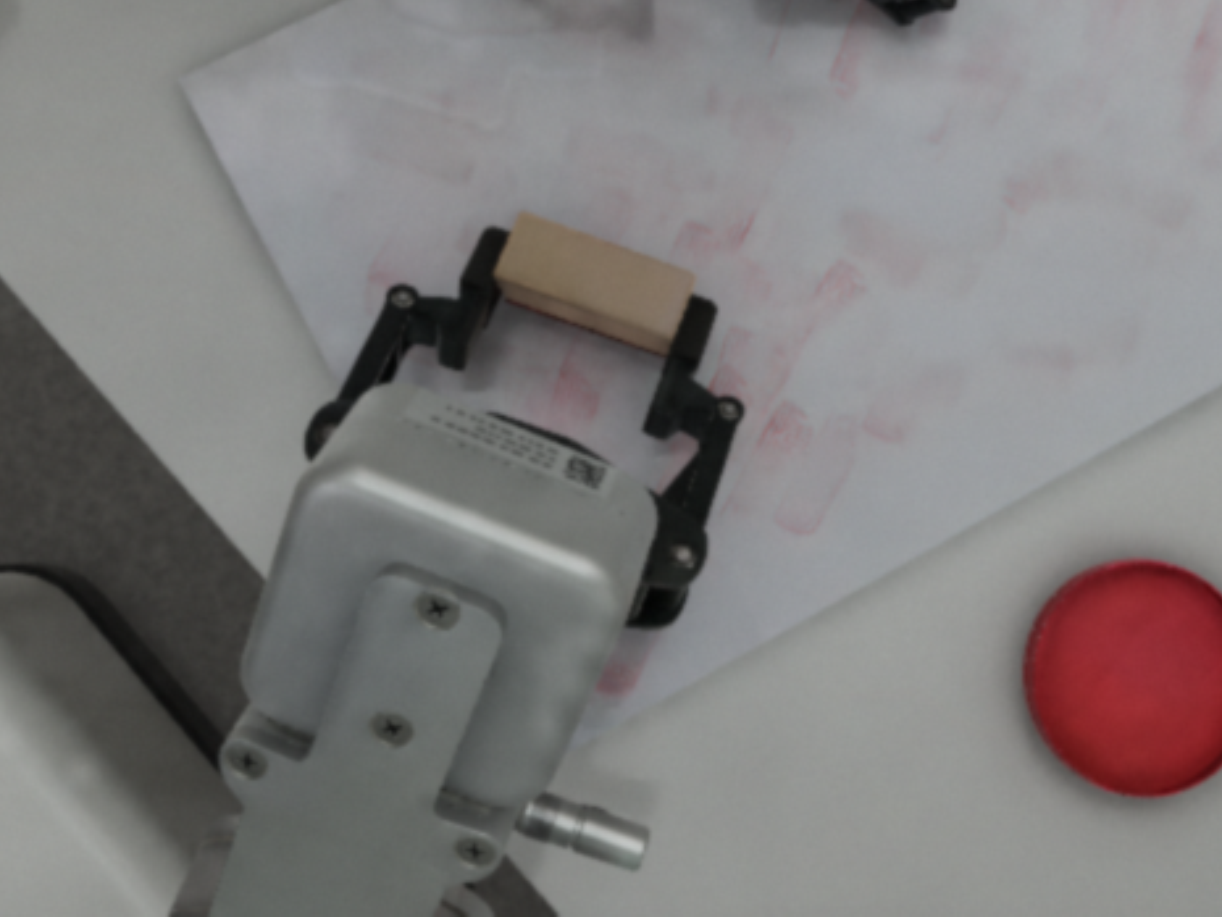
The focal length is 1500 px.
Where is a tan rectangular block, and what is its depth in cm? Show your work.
Pixel: (624, 292)
Edge pixels: (502, 251), (682, 317)
Apparent size = √((682 - 502)² + (317 - 251)²) = 192 px
Real size ≈ 4.5 cm
Distance = focal length · real size / apparent size = 1500 · 4.5 / 192 = 35.2 cm
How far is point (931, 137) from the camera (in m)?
0.425
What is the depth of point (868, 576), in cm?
40.9
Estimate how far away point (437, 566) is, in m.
0.177
